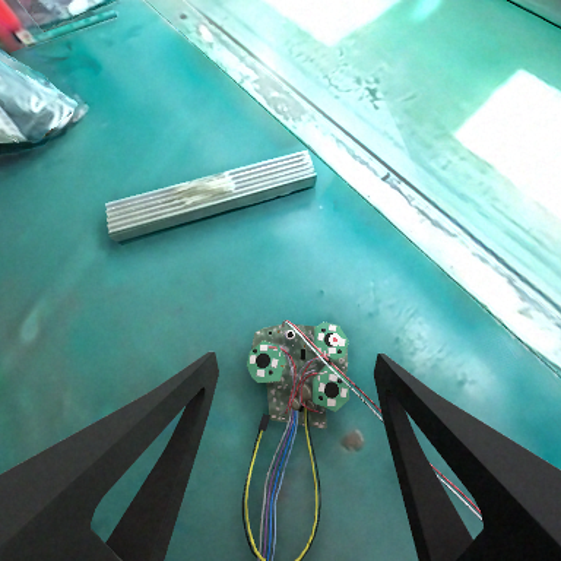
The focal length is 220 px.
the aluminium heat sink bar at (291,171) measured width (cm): 3
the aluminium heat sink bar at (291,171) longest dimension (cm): 14
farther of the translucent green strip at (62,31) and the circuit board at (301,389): translucent green strip
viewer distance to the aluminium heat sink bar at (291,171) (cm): 16
